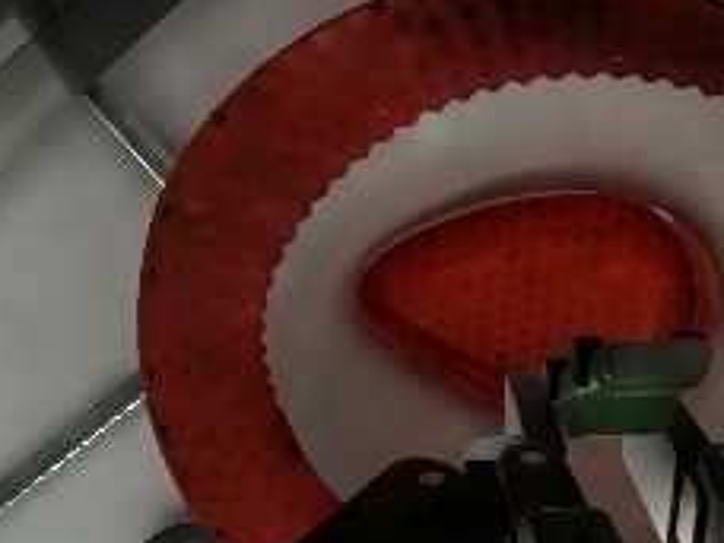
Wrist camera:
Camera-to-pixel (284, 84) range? 212 mm
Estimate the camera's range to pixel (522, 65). 211 mm
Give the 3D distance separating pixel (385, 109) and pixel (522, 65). 39 mm
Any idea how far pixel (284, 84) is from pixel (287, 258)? 50 mm
